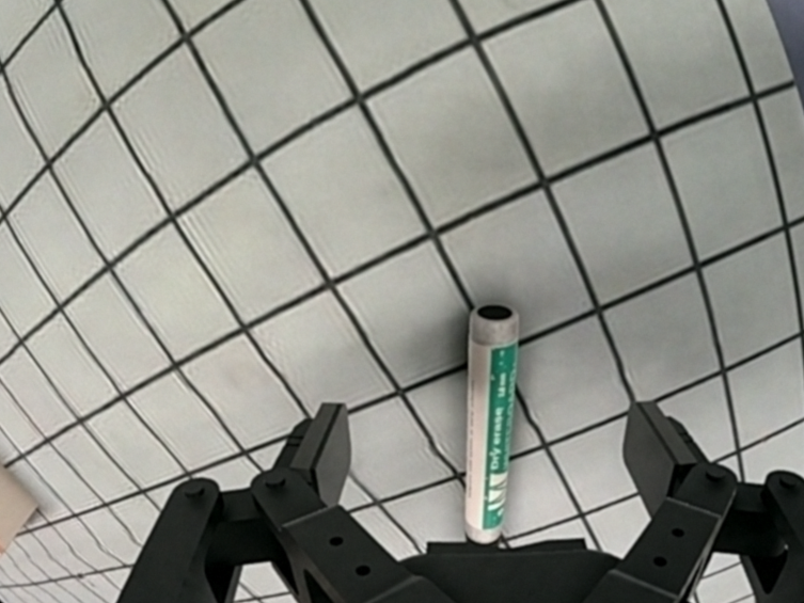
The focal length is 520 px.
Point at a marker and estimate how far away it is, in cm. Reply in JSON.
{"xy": [486, 340], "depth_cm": 16.1}
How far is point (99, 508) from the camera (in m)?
0.23
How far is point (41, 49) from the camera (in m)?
0.12
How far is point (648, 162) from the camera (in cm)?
14.9
